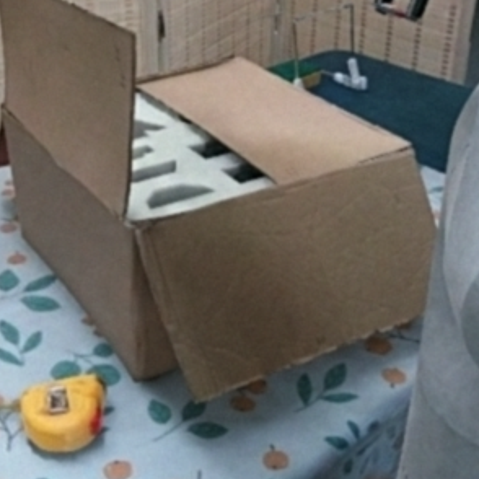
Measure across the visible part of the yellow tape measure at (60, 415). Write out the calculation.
Real size ≈ 7.4 cm
Edges: (23, 422), (104, 408)
Size in pixels = √((104 - 23)² + (422 - 408)²) = 82 px
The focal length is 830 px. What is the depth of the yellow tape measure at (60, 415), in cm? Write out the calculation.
Distance from the camera = focal length · real size / size in pixels = 830 · 7.4 / 82 = 74.9 cm
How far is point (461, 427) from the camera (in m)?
0.455
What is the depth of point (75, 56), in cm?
73.3
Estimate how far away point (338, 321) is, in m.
0.775
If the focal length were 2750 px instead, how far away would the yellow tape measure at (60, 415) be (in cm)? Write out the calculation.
Distance from the camera = focal length · real size / size in pixels = 2750 · 7.4 / 82 = 248.2 cm
